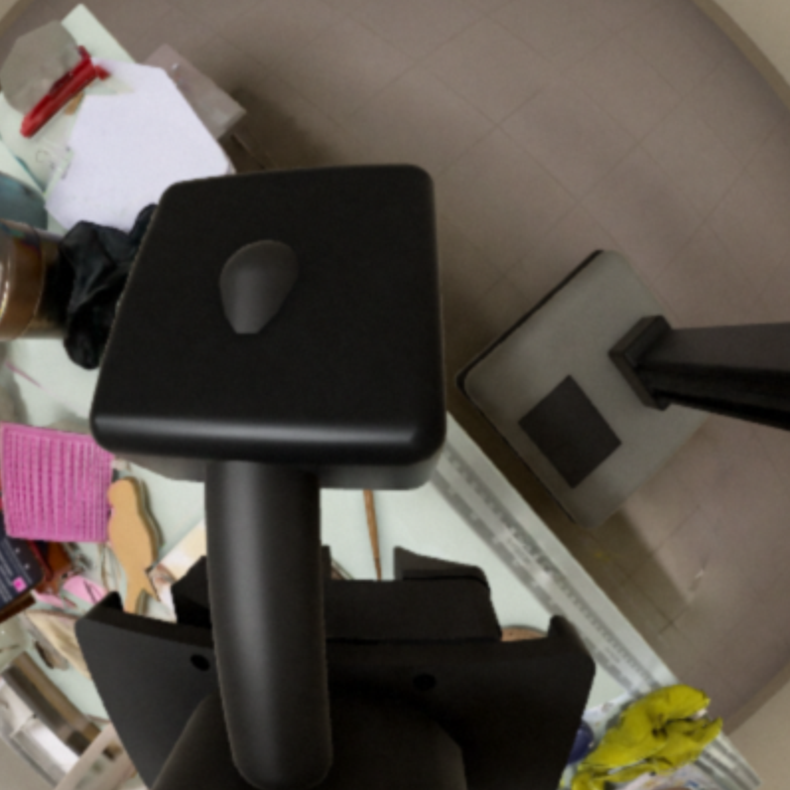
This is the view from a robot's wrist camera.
* **the yellow green cloth @ (620, 745) from gripper fingertips (millimeters):** 362
* **the pink silicone mat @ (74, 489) from gripper fingertips (millimeters):** 271
* **the large white bottle from gripper fingertips (millimeters):** 350
* **the phone @ (4, 564) from gripper fingertips (millimeters):** 338
